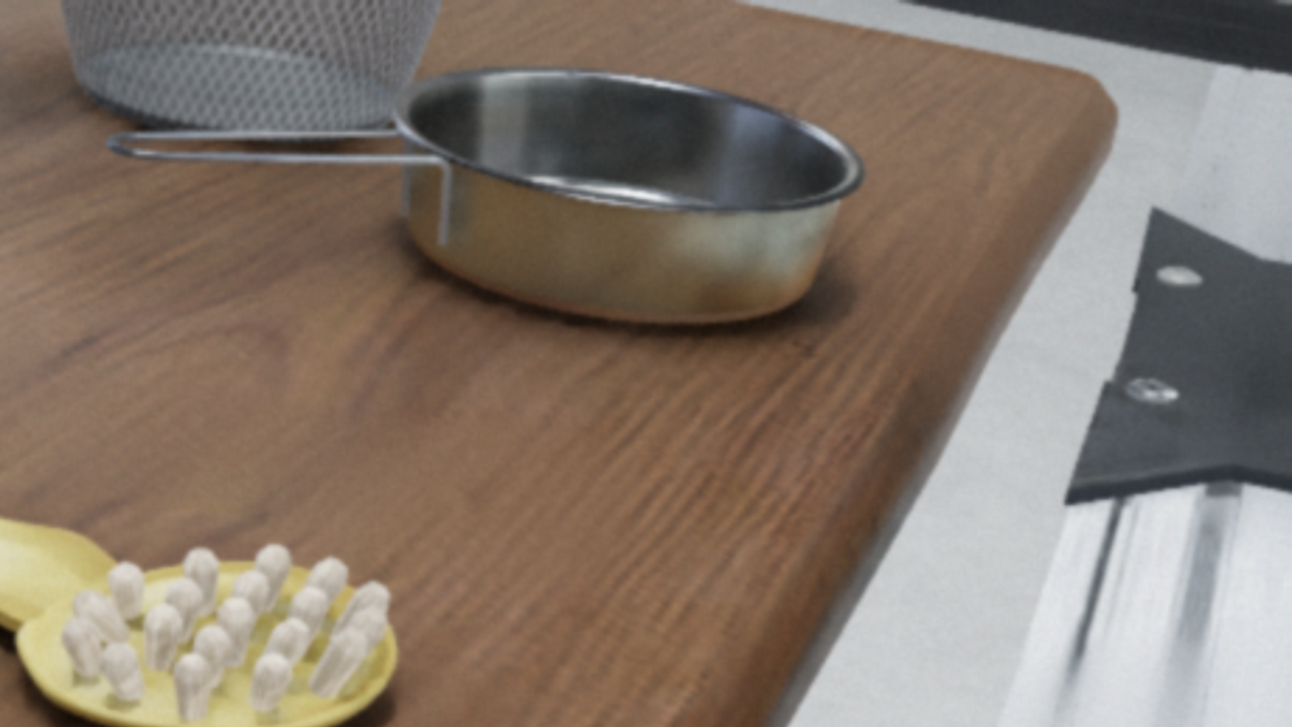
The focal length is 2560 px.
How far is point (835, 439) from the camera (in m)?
0.490
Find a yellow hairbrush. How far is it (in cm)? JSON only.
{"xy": [172, 649], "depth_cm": 35.9}
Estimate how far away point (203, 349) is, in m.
0.495
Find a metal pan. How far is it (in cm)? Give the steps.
Position in the image: (588, 217)
Endpoints: (230, 131), (830, 231)
Apparent size = sqrt((830 - 230)^2 + (231 - 131)^2) = 608 px
Real size ≈ 12.8 cm
Distance from the camera = focal length * real size / apparent size = 2560 * 12.8 / 608 = 53.9 cm
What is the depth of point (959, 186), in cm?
65.8
